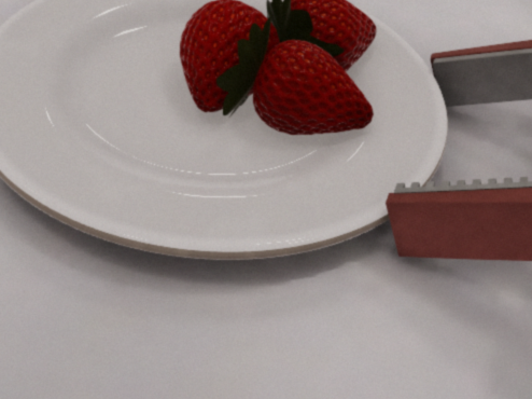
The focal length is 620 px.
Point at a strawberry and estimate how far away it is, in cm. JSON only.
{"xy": [280, 90], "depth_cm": 17.8}
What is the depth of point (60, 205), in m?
0.148
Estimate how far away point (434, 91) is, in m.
0.201
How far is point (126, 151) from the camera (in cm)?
18.0
